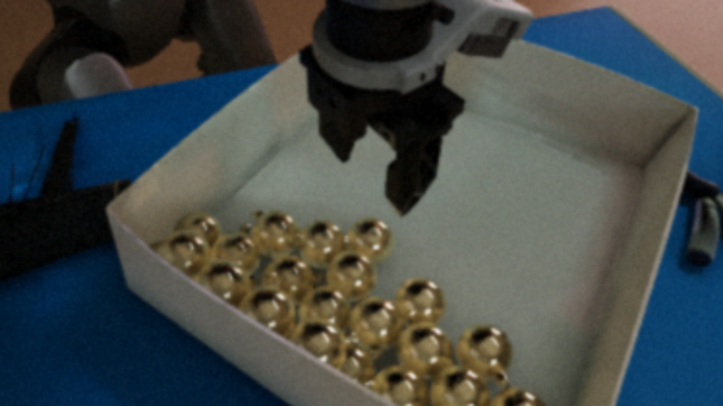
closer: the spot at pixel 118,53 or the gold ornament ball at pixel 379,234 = gold ornament ball at pixel 379,234
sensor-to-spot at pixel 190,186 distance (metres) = 0.419
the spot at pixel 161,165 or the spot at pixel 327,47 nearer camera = spot at pixel 327,47
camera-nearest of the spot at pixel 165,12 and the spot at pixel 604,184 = spot at pixel 604,184
